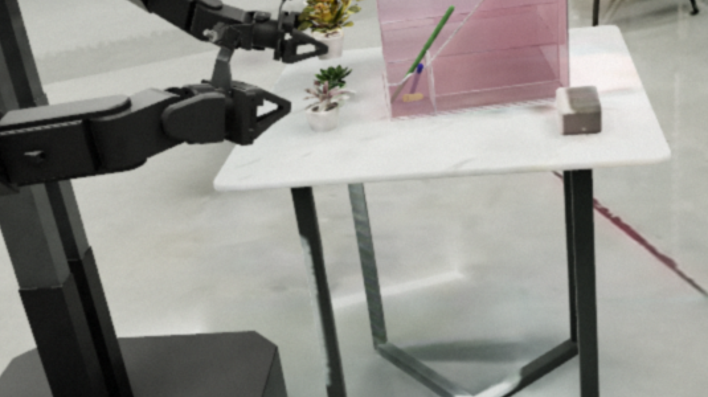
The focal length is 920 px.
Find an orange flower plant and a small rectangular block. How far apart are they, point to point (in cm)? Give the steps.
Orange flower plant: at (332, 35), depth ≈ 177.7 cm
Small rectangular block: at (576, 99), depth ≈ 146.5 cm
Offset in the image plane ≈ 41.1 cm
Depth offset = 177.7 − 146.5 = 31.2 cm
Straight-line distance = √(offset in the image plane² + depth offset²) = √(41.1² + 31.2²) = 51.6 cm
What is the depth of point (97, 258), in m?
3.001
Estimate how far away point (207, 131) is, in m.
1.064
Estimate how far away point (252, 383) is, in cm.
182.9
